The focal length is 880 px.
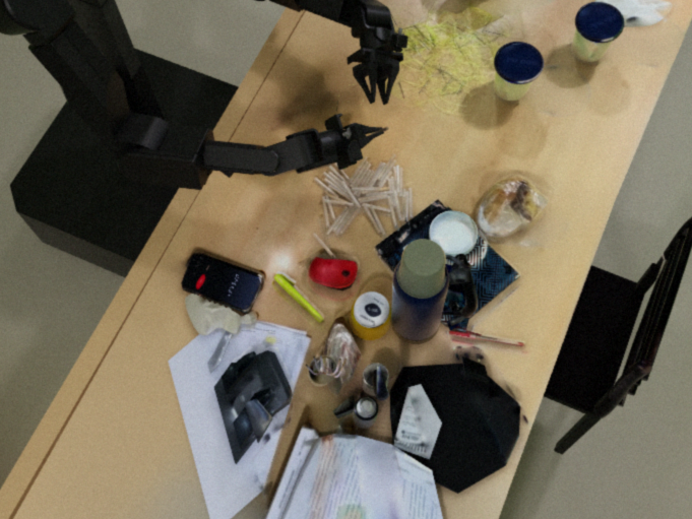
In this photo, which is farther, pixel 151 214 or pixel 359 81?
pixel 151 214

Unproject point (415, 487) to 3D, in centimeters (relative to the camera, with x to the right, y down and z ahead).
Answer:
(12.5, 41.0, 158.4)

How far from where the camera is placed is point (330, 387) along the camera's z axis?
5.462ft

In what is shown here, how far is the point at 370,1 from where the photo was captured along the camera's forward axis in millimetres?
1810

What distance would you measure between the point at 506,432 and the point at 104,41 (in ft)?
4.146

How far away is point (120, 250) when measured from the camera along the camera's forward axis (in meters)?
2.356

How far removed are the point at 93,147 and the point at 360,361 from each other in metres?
1.195

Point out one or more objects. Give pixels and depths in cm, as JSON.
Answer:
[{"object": "yellow highlighter", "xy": [280, 279], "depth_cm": 175.8}, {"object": "blue thermos", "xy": [419, 319], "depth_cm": 155.8}, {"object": "black phone", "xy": [217, 282], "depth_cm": 176.6}]

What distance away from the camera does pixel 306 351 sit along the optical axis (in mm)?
1713

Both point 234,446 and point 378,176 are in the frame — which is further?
point 378,176

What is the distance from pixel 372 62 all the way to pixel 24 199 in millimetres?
1176

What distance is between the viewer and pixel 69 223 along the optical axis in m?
2.391

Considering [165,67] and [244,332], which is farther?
[165,67]

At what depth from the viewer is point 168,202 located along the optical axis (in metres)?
2.409

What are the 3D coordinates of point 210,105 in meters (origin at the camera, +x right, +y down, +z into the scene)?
(-0.391, -0.447, 2.530)

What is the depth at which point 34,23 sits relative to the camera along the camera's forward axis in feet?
4.871

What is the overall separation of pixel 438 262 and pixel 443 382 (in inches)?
14.19

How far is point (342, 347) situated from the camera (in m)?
1.659
